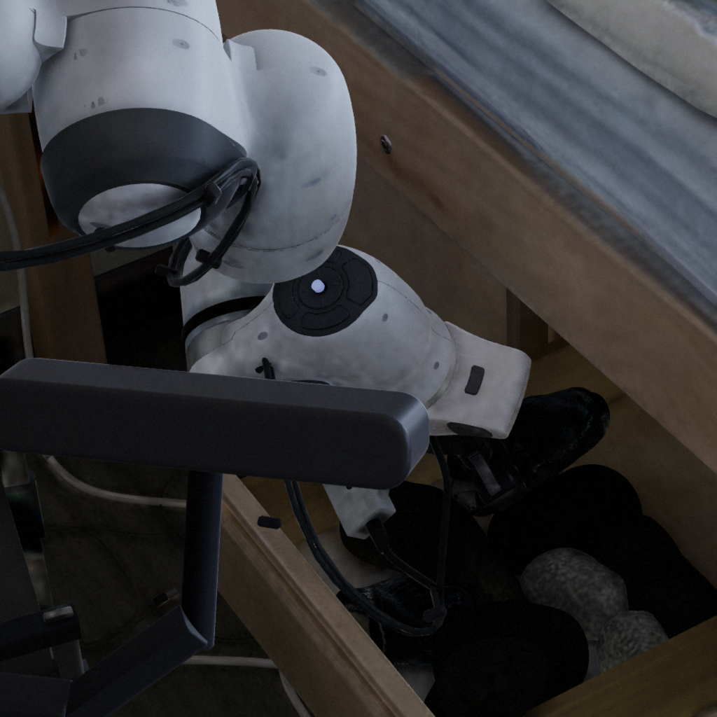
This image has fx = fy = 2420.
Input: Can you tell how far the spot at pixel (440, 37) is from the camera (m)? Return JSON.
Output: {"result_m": 1.72}
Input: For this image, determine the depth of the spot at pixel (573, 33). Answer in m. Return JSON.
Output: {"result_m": 1.58}
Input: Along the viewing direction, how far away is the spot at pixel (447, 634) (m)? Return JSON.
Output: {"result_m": 1.81}
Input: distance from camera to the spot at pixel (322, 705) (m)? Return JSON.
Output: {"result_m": 1.83}
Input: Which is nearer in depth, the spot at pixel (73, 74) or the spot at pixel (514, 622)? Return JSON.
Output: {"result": "spot at pixel (73, 74)"}
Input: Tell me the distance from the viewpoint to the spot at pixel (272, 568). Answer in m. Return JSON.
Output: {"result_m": 1.84}
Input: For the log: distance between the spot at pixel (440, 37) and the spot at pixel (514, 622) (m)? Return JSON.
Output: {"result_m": 0.43}
